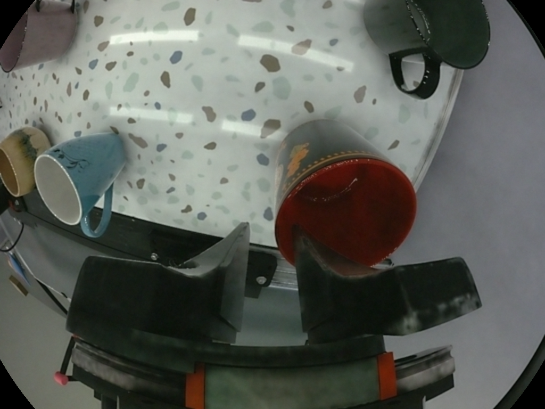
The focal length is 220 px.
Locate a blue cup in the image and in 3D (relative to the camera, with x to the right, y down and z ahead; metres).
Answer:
[98,158], at (-0.175, -0.046, 0.164)

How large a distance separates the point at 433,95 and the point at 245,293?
41.0cm

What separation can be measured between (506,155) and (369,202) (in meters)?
0.184

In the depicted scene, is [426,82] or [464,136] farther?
[464,136]

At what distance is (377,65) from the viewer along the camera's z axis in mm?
168

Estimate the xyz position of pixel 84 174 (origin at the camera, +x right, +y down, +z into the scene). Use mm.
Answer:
(-172, -27, 143)

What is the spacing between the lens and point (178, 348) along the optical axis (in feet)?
0.079

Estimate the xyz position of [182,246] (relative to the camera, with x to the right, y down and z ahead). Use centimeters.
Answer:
(-13.0, 6.2, 29.2)

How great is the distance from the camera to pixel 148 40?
0.152 m

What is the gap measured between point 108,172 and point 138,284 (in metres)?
0.222

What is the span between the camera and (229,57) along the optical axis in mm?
171

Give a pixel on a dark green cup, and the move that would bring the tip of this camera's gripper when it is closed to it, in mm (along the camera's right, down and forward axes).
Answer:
(438, 45), offset (166, -166, -17)

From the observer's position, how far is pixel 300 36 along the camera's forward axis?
0.158m

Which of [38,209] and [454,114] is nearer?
[454,114]

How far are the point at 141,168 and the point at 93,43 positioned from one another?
0.181 m

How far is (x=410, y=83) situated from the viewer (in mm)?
173

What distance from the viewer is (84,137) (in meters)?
0.160

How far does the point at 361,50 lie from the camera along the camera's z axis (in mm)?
161

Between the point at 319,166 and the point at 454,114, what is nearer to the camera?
the point at 319,166
